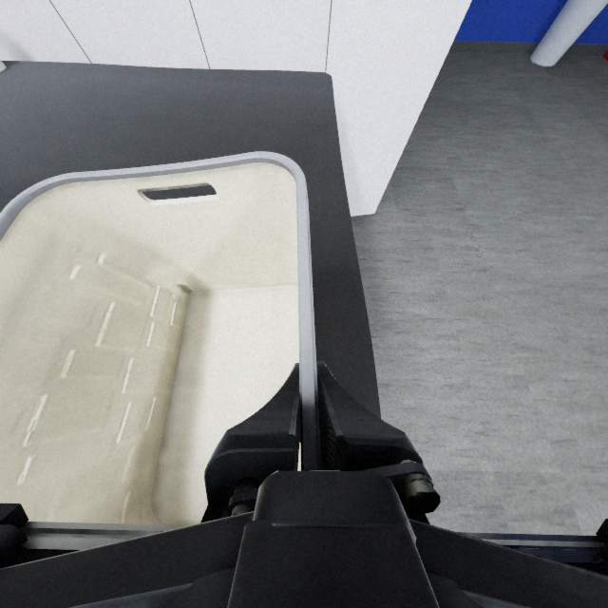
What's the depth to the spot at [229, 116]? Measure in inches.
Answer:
It's 21.2 in away.
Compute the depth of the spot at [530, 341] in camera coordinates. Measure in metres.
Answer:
It's roughly 1.077 m from the lens.
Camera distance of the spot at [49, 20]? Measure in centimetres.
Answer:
58.3 cm from the camera.
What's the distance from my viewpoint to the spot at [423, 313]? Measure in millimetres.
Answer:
The spot at [423, 313] sits about 1129 mm away.
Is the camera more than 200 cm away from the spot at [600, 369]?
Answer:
No.
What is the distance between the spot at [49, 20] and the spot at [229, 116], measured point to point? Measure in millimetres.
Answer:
I get 652 mm.
